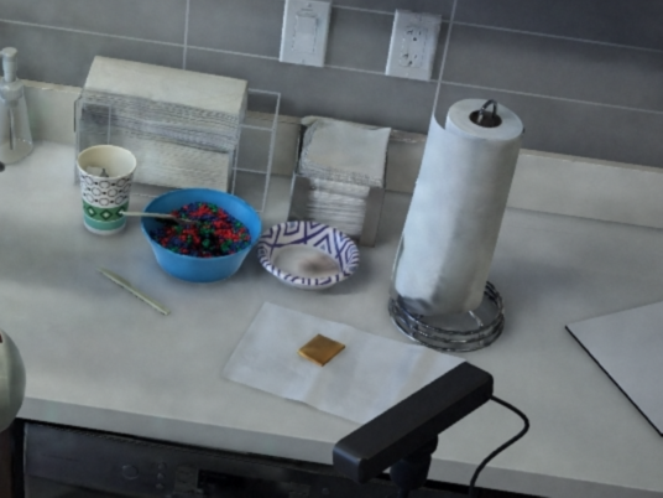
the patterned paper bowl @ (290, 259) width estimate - 0.15 meters
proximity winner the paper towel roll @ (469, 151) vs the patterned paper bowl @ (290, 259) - The paper towel roll
